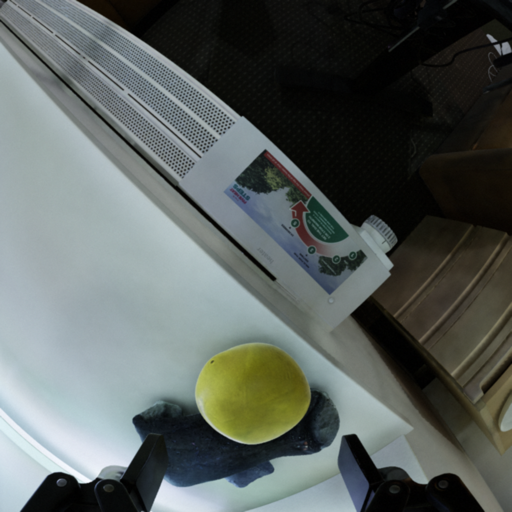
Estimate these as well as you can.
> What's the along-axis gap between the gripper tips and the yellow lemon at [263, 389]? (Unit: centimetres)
1.7 cm
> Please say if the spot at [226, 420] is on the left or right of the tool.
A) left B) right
A
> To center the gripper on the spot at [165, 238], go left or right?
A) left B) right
A
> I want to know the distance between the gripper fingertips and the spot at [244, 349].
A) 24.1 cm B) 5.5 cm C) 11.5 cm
B
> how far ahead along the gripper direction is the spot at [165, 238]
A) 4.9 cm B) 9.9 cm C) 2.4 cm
A
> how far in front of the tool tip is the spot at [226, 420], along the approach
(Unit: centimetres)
1.2 cm
